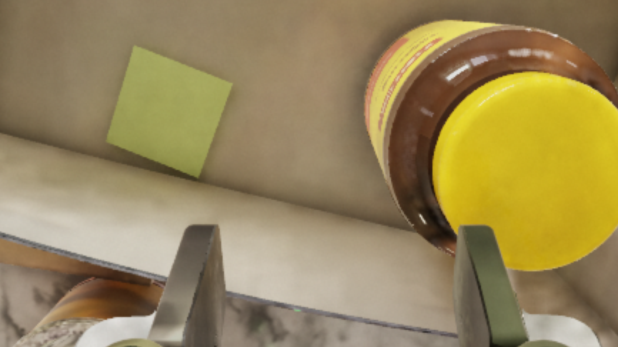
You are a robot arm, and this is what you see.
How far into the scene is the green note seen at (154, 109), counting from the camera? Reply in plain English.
From the lens, the green note seen at (154, 109) is about 357 mm away.
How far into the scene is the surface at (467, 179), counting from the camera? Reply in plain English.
From the lens, the surface at (467, 179) is about 197 mm away.
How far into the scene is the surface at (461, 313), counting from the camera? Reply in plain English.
From the lens, the surface at (461, 313) is about 141 mm away.
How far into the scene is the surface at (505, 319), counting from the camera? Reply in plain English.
From the lens, the surface at (505, 319) is about 118 mm away.
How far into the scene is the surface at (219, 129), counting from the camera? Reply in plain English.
From the lens, the surface at (219, 129) is about 361 mm away.
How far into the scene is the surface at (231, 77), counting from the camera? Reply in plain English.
From the lens, the surface at (231, 77) is about 356 mm away.
